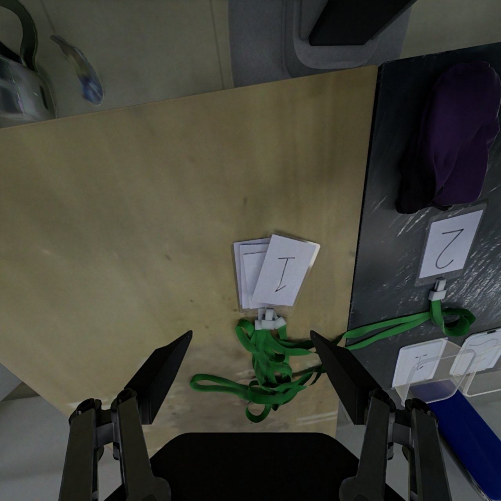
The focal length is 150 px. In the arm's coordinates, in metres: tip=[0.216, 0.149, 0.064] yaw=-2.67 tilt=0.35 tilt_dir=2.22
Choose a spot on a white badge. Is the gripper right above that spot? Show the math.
White badge: at (292, 255)
Going straight down, the gripper lands at: (247, 281)
Error right in the picture ≈ 0.060 m
Error up in the picture ≈ 0.040 m
Picture right, in the arm's axes = (cos(yaw), sin(yaw)) = (cos(-2.67), sin(-2.67)) = (-0.891, -0.454)
Picture up, in the arm's axes = (-sin(yaw), cos(yaw)) = (0.454, -0.891)
Move = error right × picture right + error up × picture up = 0.060 × (-0.891, -0.454) + 0.040 × (0.454, -0.891) = (-0.035, -0.063) m
New position = tip + move = (0.216, 0.149) + (-0.035, -0.063) = (0.181, 0.086) m
Distance to move = √((-0.035)² + (-0.063)²) = 0.072 m
Lined up (within 0.02 m)? 0.072 ≥ 0.02, so no
